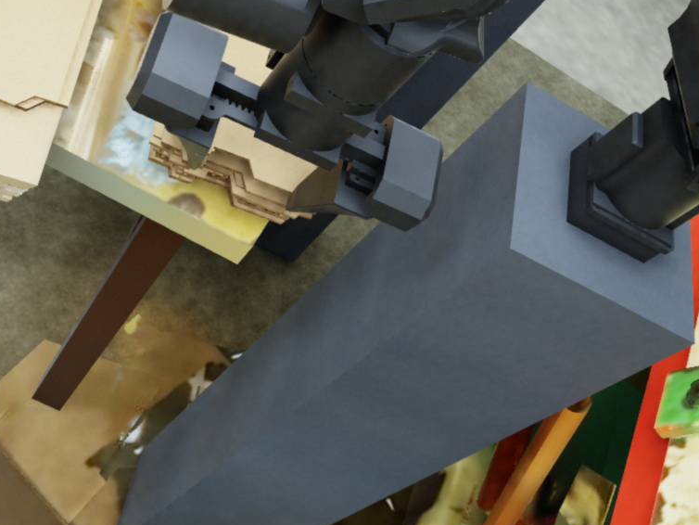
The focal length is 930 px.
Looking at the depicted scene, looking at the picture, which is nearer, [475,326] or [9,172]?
[9,172]

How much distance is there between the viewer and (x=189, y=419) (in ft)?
3.500

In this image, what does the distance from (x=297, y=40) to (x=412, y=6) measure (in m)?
0.064

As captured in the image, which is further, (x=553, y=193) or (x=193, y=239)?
(x=193, y=239)

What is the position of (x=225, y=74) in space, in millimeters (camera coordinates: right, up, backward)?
(-69, 105, -515)

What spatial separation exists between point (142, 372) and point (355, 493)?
0.539 metres

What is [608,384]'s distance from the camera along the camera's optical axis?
2.059ft

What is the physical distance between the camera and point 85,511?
1.169 meters

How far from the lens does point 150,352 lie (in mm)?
1335

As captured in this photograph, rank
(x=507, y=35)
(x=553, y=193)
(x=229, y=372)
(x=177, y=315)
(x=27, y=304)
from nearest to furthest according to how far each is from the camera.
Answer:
(x=553, y=193) → (x=229, y=372) → (x=507, y=35) → (x=27, y=304) → (x=177, y=315)

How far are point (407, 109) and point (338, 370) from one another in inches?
23.15

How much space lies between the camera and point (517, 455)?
1.219 meters

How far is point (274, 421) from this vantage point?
2.558 ft

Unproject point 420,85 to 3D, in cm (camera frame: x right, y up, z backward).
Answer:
(8.9, 22.2, -116.8)

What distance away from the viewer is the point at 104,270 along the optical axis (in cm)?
135.9

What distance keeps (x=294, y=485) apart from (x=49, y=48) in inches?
18.76

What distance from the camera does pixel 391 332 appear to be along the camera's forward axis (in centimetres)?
63.4

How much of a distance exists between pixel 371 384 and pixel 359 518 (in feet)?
2.454

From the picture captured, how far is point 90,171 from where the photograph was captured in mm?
603

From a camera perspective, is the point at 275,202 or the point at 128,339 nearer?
the point at 275,202

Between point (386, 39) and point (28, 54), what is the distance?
0.829 ft

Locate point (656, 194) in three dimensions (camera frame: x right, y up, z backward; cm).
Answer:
(17.6, 3.9, -53.5)

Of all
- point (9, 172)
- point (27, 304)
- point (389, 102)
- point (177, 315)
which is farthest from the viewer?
point (177, 315)
